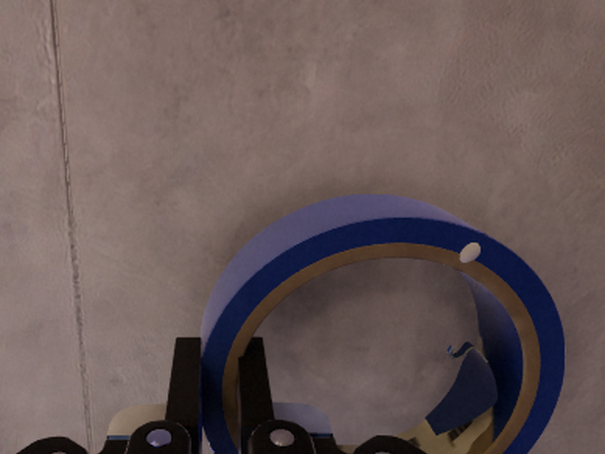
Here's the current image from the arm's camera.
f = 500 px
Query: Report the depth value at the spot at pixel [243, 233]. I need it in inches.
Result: About 7 in.
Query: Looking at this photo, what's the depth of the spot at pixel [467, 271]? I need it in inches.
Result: It's 5 in away.
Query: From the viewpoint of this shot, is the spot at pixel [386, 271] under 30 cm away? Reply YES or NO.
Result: YES
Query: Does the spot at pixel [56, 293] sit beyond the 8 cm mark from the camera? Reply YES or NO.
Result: YES
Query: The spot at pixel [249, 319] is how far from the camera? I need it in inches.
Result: 5 in, roughly.
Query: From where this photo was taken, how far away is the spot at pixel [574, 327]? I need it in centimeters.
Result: Looks like 20 cm.
